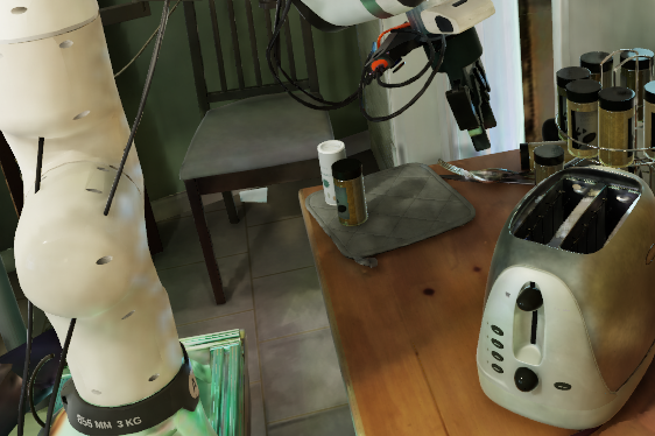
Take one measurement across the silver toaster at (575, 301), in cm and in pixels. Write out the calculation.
Physical size ≈ 28.5 cm
Endpoints: (551, 425), (603, 166)
Size in the image = √((603 - 551)² + (425 - 166)²) = 264 px
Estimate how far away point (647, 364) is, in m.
0.900
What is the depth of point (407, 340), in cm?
100.0
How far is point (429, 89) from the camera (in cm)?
264.3
